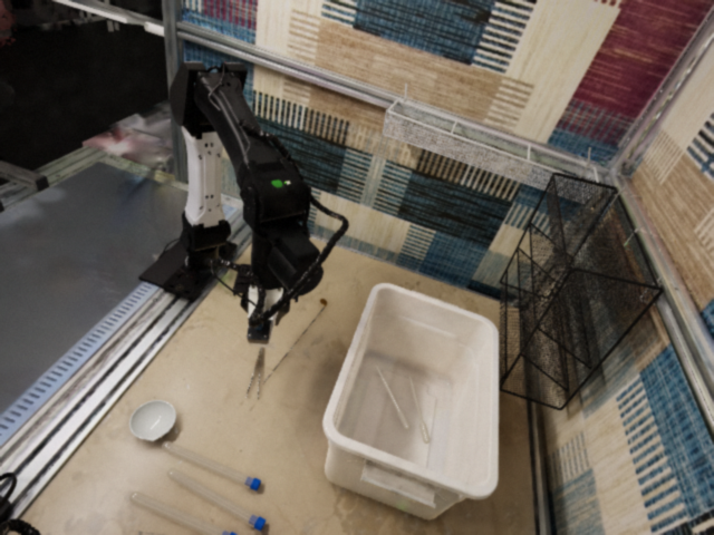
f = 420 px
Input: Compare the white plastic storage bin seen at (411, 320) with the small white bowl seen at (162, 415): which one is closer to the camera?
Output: the small white bowl
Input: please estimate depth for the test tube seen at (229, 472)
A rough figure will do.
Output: The test tube seen at (229, 472) sits about 24 inches away.
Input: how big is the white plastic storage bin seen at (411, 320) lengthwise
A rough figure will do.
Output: close to 13 inches
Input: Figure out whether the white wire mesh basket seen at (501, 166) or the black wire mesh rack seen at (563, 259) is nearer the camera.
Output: The black wire mesh rack sits closer.
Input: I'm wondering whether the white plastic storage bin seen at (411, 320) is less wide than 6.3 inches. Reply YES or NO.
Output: NO
